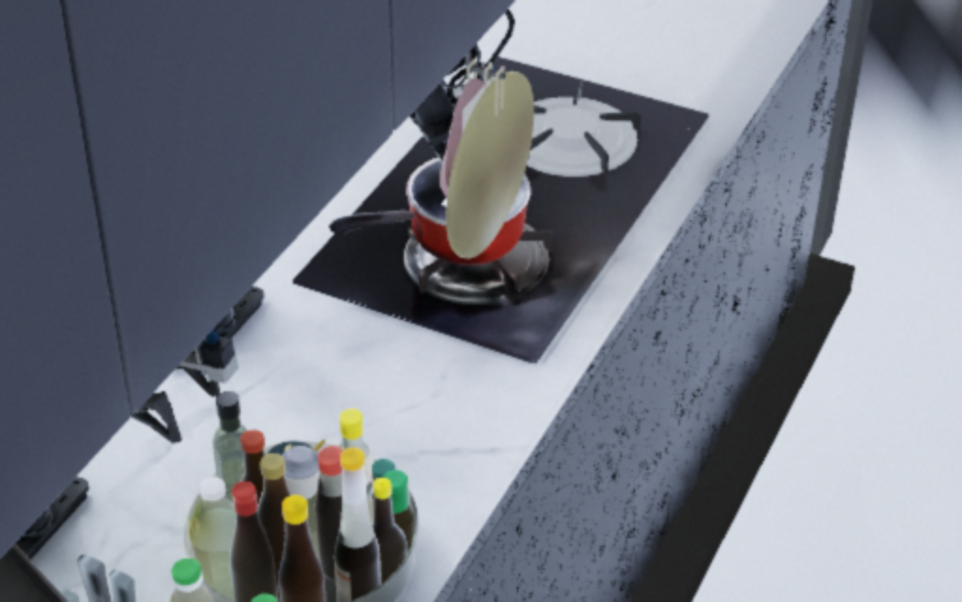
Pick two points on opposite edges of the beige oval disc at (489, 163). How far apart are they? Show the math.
Real size ≈ 22.2 cm
Opposite edges: (459, 255), (520, 73)
Apparent size = √((520 − 459)² + (255 − 73)²) = 192 px
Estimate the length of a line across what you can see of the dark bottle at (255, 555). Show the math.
Real size ≈ 5.2 cm
Opposite edges: (229, 559), (272, 554)
Apparent size = √((272 − 229)² + (559 − 554)²) = 43 px
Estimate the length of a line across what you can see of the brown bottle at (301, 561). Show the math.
Real size ≈ 4.7 cm
Opposite edges: (280, 563), (318, 560)
Apparent size = √((318 − 280)² + (563 − 560)²) = 38 px
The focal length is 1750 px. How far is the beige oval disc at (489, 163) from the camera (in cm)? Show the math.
Depth = focal length × real size ÷ apparent size = 1750 × 22.2 ÷ 192 = 202.3 cm
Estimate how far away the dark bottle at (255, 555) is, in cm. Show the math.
Depth = focal length × real size ÷ apparent size = 1750 × 5.2 ÷ 43 = 211.6 cm
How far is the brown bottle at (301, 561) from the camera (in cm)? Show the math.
Depth = focal length × real size ÷ apparent size = 1750 × 4.7 ÷ 38 = 216.4 cm
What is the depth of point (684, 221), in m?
2.913
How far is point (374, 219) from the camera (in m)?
2.671
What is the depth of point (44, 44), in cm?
116.8
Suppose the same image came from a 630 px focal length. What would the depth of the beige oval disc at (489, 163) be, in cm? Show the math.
Depth = focal length × real size ÷ apparent size = 630 × 22.2 ÷ 192 = 72.8 cm
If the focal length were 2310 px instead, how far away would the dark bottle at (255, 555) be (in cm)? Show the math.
Depth = focal length × real size ÷ apparent size = 2310 × 5.2 ÷ 43 = 279.3 cm
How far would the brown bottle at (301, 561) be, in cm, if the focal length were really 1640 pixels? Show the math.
Depth = focal length × real size ÷ apparent size = 1640 × 4.7 ÷ 38 = 202.8 cm
